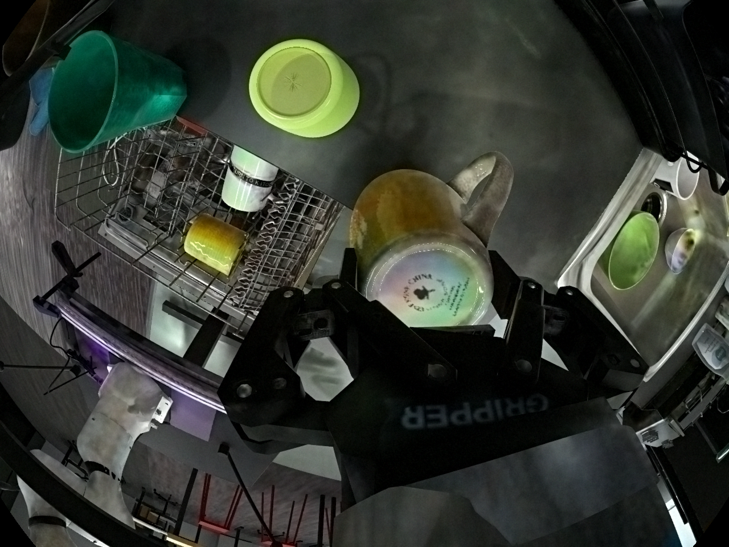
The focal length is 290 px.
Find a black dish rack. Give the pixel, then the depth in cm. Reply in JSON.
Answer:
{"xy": [641, 102], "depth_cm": 16.1}

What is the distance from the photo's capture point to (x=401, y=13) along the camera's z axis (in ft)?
0.587

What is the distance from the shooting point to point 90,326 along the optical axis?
0.449 meters

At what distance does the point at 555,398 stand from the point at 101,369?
940mm

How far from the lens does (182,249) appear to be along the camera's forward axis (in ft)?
2.000

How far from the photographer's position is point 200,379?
0.536 meters

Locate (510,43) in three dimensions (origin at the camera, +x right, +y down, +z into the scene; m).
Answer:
(0.132, -0.209, 0.187)

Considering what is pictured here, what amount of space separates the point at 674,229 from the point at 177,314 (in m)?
1.931

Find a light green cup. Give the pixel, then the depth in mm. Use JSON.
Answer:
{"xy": [278, 85], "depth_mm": 142}

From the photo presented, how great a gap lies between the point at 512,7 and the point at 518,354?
0.298 metres

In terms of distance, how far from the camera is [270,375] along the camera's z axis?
7.4cm

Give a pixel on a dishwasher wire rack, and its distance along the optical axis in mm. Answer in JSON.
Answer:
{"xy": [193, 146], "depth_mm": 484}

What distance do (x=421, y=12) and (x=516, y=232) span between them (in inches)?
9.16

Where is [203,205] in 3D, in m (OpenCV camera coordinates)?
(-0.396, -0.165, 0.635)

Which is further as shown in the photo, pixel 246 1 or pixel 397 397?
pixel 246 1

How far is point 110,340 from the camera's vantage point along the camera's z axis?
0.466 m

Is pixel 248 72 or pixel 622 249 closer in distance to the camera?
pixel 248 72

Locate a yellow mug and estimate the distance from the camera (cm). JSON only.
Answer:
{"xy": [439, 281], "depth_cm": 13.1}

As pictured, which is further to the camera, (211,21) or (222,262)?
(222,262)

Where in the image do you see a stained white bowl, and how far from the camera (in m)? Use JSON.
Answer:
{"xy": [675, 244], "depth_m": 0.376}

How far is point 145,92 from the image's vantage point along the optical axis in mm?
141

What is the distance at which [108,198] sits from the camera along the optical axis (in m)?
1.046
